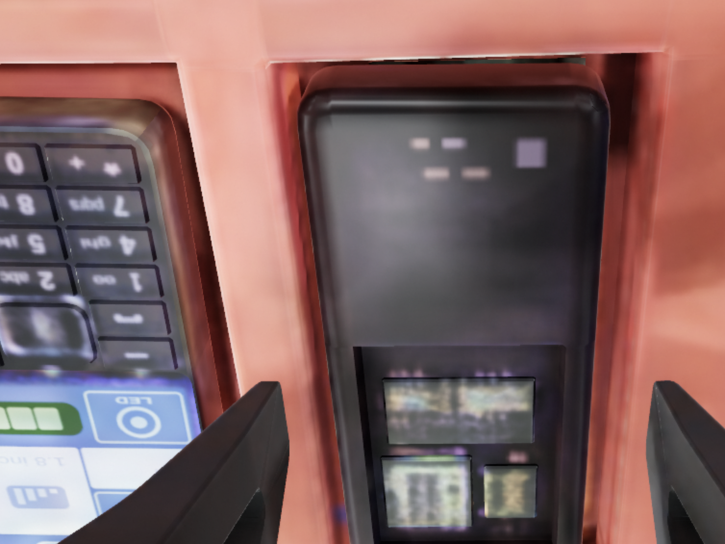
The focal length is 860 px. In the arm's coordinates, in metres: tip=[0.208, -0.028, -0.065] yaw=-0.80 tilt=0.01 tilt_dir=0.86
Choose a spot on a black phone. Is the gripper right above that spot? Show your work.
Black phone: at (412, 193)
Where the gripper would land: (469, 318)
Gap right in the image ≈ -0.009 m
Gap up in the image ≈ 0.024 m
Image right, in the arm's axes = (cos(yaw), sin(yaw)) = (cos(-0.80), sin(-0.80)) = (0.697, -0.717)
Image up, in the arm's axes = (-sin(yaw), cos(yaw)) = (0.717, 0.697)
Move = gap right × image right + gap up × image up = -0.009 × (0.697, -0.717) + 0.024 × (0.717, 0.697) = (0.011, 0.023) m
Goal = tip + move = (0.208, -0.028) + (0.011, 0.023) = (0.219, -0.005) m
Distance to move = √(0.011² + 0.023²) = 0.025 m
Lined up (within 0.02 m)? 0.025 ≥ 0.02, so no
